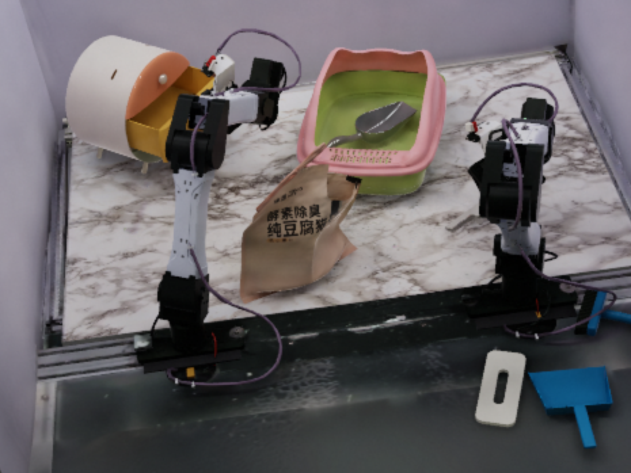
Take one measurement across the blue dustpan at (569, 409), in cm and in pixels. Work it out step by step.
Real size ~ 10.6 cm
Endpoints: (545, 412), (610, 406)
Size in pixels = sqrt((610 - 545)**2 + (412 - 406)**2) = 65 px
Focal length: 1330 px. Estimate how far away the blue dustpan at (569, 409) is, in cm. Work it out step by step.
Distance from the camera = focal length * real size / size in pixels = 1330 * 10.6 / 65 = 216.9 cm
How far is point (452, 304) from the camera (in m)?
2.448
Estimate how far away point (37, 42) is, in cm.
298.0
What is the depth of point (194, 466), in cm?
224.4
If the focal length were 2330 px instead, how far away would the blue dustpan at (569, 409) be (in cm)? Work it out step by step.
Distance from the camera = focal length * real size / size in pixels = 2330 * 10.6 / 65 = 380.0 cm
